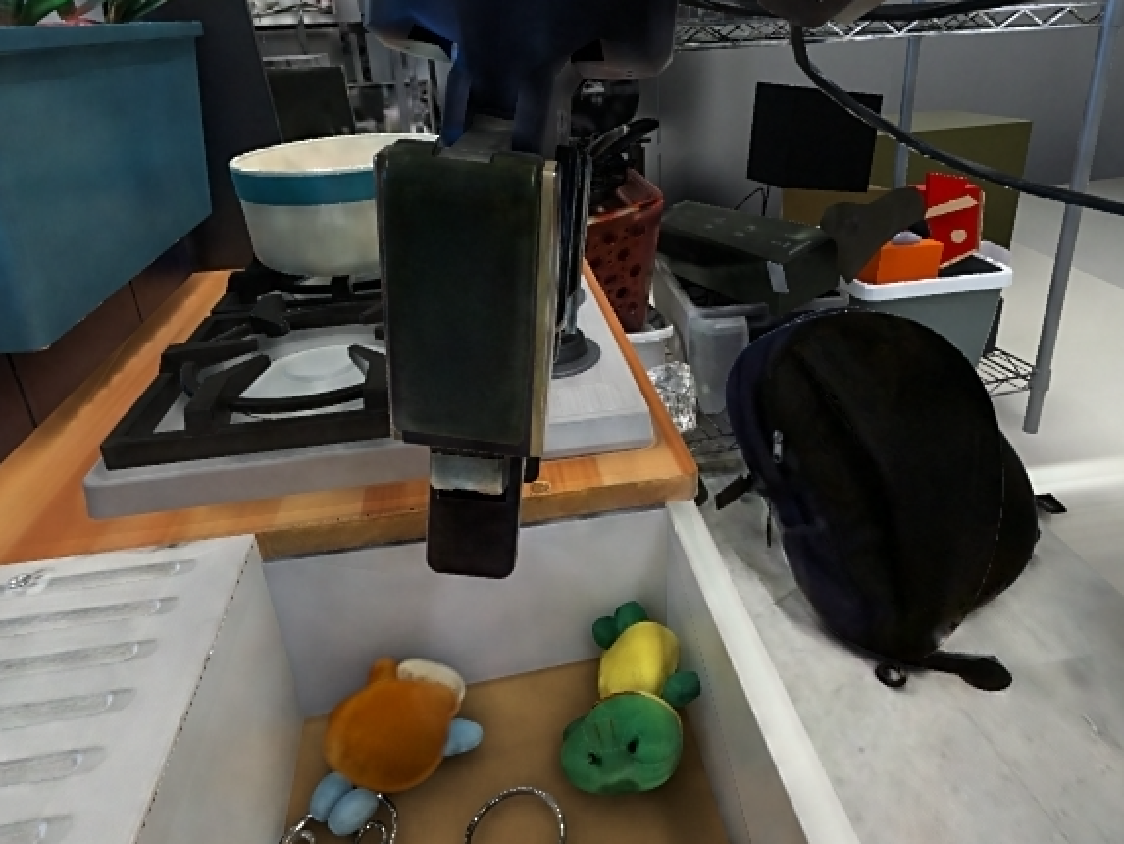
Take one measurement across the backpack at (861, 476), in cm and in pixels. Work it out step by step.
Physical size ≈ 42.8 cm
Endpoints: (734, 435), (1039, 534)
Size in the image = sqrt((1039 - 734)^2 + (534 - 435)^2) = 321 px
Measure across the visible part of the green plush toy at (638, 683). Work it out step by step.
Physical size ≈ 6.1 cm
Endpoints: (608, 794), (656, 622)
Size in the image = sqrt((656 - 608)^2 + (794 - 622)^2) = 179 px
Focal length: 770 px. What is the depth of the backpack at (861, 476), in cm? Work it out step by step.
Depth = focal length * physical size / size in the image = 770 * 42.8 / 321 = 102.7 cm
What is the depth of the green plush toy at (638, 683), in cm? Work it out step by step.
Depth = focal length * physical size / size in the image = 770 * 6.1 / 179 = 26.2 cm
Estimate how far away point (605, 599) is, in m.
0.309
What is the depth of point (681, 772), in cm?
27.0
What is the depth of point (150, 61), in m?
0.406
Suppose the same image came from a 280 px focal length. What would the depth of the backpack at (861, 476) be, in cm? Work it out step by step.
Depth = focal length * physical size / size in the image = 280 * 42.8 / 321 = 37.3 cm
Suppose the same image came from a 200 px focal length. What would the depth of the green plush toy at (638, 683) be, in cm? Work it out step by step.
Depth = focal length * physical size / size in the image = 200 * 6.1 / 179 = 6.8 cm
